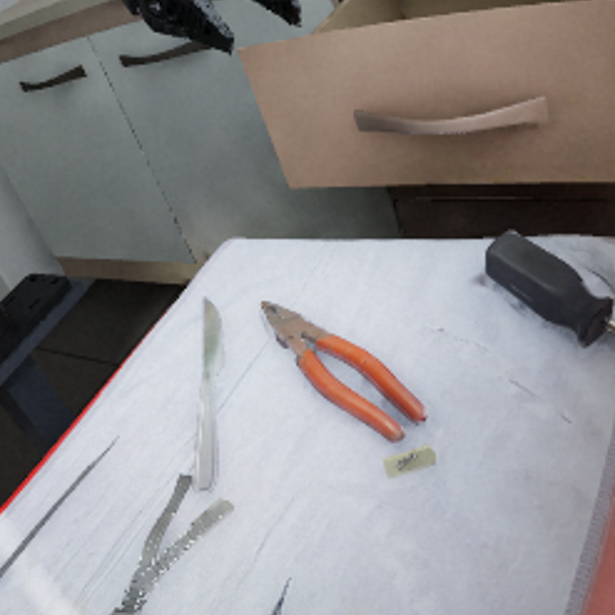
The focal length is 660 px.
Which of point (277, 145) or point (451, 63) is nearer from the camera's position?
point (451, 63)

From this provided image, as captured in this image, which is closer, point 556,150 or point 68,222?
point 556,150

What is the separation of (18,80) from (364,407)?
0.965m

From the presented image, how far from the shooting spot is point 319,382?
0.434m

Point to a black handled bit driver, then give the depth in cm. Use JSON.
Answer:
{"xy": [516, 270], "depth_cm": 43.5}

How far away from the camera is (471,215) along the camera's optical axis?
88.2 centimetres

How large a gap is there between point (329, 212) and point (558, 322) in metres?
0.608

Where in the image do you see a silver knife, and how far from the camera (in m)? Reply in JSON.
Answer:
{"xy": [207, 471], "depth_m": 0.408}

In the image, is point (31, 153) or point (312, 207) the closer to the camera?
point (312, 207)

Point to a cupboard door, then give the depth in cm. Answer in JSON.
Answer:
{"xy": [46, 148], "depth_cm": 115.3}

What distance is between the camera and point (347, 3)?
0.692m

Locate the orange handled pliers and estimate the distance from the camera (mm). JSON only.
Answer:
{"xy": [297, 337], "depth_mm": 473}

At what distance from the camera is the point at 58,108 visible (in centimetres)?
106.3

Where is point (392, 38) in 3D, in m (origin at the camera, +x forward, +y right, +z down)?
(0.509, 0.075, -0.216)

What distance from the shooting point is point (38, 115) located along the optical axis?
3.600ft

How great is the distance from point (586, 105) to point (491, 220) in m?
0.396

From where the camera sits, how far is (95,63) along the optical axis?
95.7 cm

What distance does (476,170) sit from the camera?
56.5cm

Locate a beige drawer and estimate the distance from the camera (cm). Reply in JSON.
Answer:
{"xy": [414, 113], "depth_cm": 55.1}

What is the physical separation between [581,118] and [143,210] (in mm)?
850

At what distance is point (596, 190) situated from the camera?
77.4cm

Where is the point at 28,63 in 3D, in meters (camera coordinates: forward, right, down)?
(1.013, -0.472, -0.421)
